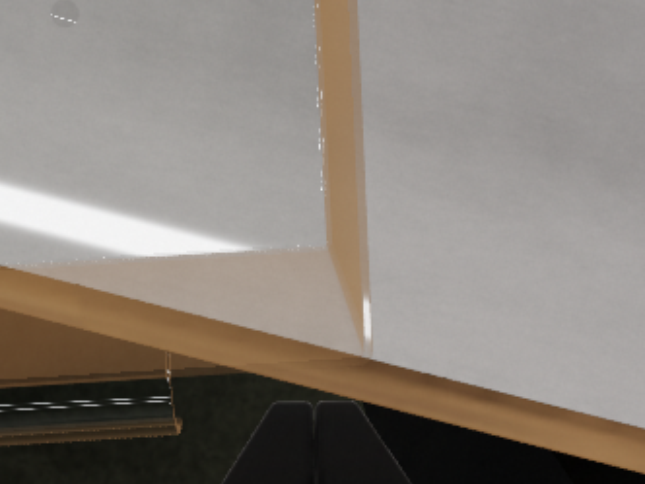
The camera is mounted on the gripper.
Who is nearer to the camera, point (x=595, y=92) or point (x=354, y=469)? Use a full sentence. In this photo, of point (x=595, y=92) and point (x=354, y=469), the one closer to the camera is point (x=354, y=469).
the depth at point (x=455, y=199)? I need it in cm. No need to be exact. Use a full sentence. Along the camera's viewing axis, point (x=455, y=199) is 32cm out.
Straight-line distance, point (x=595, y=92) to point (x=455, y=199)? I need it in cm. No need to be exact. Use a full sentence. Going straight from point (x=595, y=92) to point (x=455, y=199) covers 5cm.
